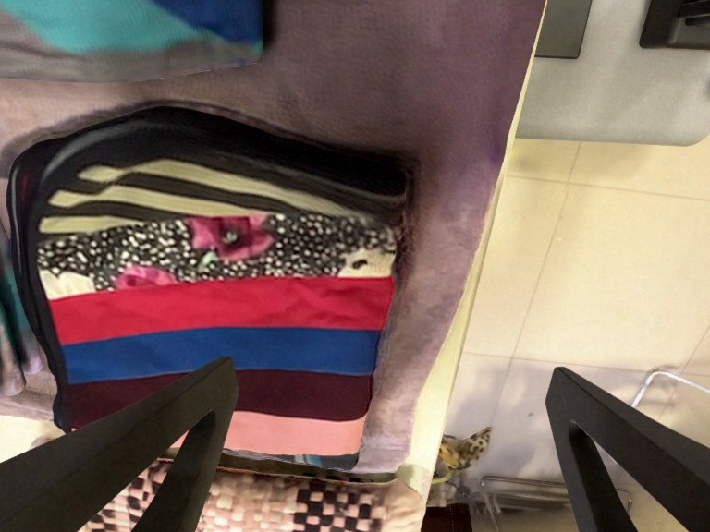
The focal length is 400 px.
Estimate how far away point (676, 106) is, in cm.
70.6
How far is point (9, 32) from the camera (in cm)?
19.1
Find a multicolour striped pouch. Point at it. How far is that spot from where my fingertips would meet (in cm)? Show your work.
Where the fingertips would meet: pixel (392, 378), depth: about 11.6 cm
Multicolour striped pouch: pixel (264, 267), depth: about 24.3 cm
Forward = object depth - fingertip depth = 24.3 - 11.6 = 12.7 cm
Right of the fingertips: about -7.6 cm
Down from the fingertips: about -3.1 cm
Distance = sqrt(forward^2 + right^2 + down^2) = sqrt(12.7^2 + (-7.6)^2 + (-3.1)^2) = 15.1 cm
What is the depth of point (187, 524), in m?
0.092
